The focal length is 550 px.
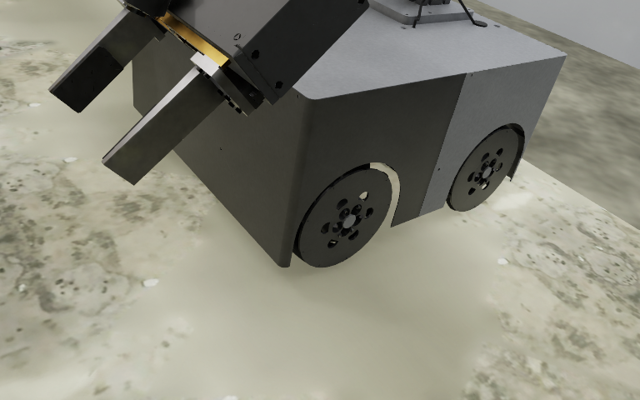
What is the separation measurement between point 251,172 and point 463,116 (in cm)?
34.3

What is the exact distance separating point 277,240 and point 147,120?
0.482 metres

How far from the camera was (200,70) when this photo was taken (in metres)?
0.297

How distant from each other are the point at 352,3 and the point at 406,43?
57.7 cm

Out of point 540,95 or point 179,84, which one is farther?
point 540,95

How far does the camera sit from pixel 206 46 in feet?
0.995

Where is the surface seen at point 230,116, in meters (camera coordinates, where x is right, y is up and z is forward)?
(-0.129, 0.121, 0.792)

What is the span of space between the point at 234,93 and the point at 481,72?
606 millimetres

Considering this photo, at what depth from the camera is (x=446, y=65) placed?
80.9 cm

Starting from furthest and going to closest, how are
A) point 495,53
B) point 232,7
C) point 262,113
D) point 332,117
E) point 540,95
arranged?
point 540,95 > point 495,53 > point 262,113 > point 332,117 > point 232,7

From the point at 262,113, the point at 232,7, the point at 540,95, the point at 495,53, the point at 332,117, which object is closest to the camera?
the point at 232,7

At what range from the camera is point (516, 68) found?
2.871ft

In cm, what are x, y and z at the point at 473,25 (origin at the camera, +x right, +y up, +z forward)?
(28.3, 32.2, 101.2)

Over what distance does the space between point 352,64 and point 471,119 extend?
242 millimetres

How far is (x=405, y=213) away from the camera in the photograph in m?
0.915

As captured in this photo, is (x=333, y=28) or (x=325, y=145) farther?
(x=325, y=145)

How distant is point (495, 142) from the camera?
978 millimetres

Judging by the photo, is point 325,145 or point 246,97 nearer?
point 246,97

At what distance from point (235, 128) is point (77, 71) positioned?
431 millimetres

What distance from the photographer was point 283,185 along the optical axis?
72.4 cm

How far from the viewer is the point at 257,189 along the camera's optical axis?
2.571 ft

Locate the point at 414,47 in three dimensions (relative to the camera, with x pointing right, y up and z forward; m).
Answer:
(0.147, 0.236, 0.851)

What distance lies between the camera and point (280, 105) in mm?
684
